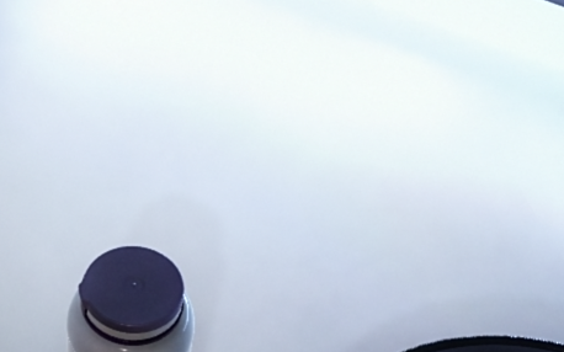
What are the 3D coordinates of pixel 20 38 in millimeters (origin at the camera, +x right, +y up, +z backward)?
(-130, 68, -946)

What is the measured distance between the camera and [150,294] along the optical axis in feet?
2.378

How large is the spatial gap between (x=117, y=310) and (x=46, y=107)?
22.3 centimetres

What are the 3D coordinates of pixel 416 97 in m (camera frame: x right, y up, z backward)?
(0.066, 0.039, -0.947)

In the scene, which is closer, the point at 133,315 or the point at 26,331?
the point at 133,315

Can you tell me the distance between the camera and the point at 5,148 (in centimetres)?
90.0

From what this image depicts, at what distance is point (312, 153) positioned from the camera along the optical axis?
0.917m

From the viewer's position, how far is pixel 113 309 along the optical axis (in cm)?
71.9

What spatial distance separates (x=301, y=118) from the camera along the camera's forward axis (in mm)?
931

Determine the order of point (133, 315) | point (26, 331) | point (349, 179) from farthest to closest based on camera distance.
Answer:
point (349, 179) > point (26, 331) > point (133, 315)

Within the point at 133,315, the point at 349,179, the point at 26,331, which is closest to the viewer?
the point at 133,315

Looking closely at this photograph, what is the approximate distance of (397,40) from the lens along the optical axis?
0.972 metres

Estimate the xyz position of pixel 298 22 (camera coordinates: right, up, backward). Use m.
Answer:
(0.008, 0.078, -0.973)

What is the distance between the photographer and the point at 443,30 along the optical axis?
98.0 cm

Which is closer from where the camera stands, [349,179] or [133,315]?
[133,315]

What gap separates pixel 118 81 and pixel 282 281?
0.141m

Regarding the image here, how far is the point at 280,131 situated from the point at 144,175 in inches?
2.84

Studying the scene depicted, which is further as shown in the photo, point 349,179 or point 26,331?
point 349,179

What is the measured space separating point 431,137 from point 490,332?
116 mm

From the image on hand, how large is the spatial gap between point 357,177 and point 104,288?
8.53 inches

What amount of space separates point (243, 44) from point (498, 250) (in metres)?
0.170

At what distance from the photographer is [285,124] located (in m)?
0.927

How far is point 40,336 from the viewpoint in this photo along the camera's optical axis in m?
0.833
